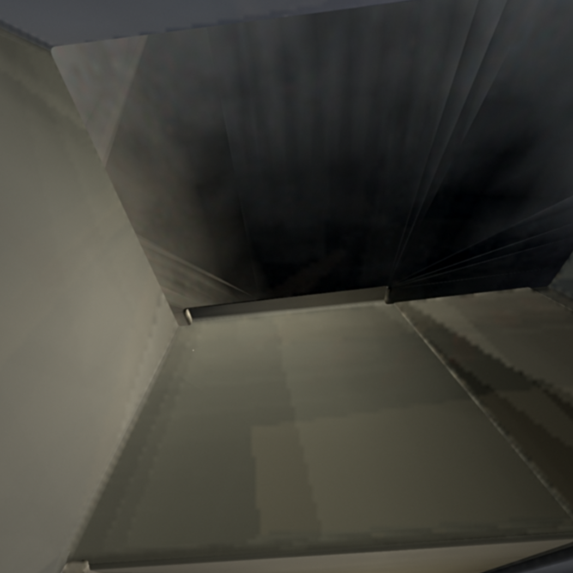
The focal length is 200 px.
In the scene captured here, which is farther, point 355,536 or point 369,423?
point 369,423

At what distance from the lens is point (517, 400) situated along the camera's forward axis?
0.091 m

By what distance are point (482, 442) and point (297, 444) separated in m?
0.062

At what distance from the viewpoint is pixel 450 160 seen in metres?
0.089

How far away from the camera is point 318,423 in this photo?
0.087 m

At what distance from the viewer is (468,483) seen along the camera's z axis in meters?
0.074

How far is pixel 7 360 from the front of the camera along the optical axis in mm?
47

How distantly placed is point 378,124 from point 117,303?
0.130m

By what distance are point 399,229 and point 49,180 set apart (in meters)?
0.142

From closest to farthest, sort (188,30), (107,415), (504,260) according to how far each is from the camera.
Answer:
(188,30) < (107,415) < (504,260)

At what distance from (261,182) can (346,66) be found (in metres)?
0.050

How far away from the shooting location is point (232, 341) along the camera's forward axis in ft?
0.390

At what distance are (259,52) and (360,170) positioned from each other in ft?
0.190

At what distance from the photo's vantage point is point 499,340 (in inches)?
4.40

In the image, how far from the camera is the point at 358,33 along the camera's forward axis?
2.38 inches

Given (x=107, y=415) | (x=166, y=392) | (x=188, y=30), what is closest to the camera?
(x=188, y=30)

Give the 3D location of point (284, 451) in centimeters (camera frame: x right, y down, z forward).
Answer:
(-0.2, 5.6, 8.0)

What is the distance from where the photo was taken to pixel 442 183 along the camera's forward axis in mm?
95

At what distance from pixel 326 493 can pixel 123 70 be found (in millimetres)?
155

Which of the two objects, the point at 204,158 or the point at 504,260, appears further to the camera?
the point at 504,260

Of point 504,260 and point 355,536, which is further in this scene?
point 504,260

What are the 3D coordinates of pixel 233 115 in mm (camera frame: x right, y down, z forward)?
(-21, -67, 69)

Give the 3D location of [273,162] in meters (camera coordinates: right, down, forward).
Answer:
(-0.007, -0.055, 0.080)
